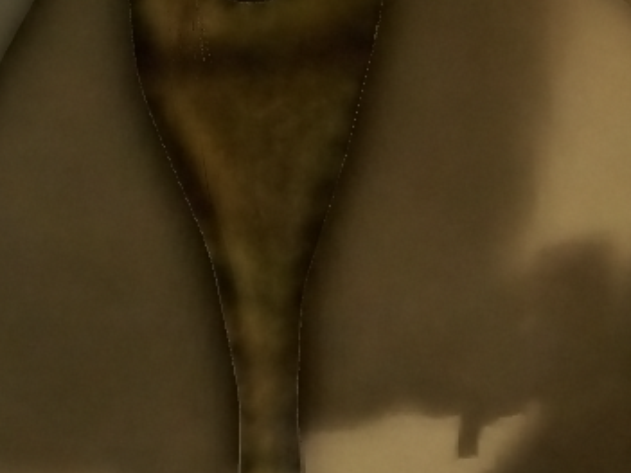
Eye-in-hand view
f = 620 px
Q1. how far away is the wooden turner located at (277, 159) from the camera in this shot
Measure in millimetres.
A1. 137 millimetres from the camera.

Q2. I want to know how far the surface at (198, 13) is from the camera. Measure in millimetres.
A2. Depth: 130 millimetres.

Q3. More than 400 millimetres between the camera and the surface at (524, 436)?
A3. Nope.

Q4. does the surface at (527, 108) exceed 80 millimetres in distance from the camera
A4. Yep.

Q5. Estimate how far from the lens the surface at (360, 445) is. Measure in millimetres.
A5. It's about 163 millimetres away.

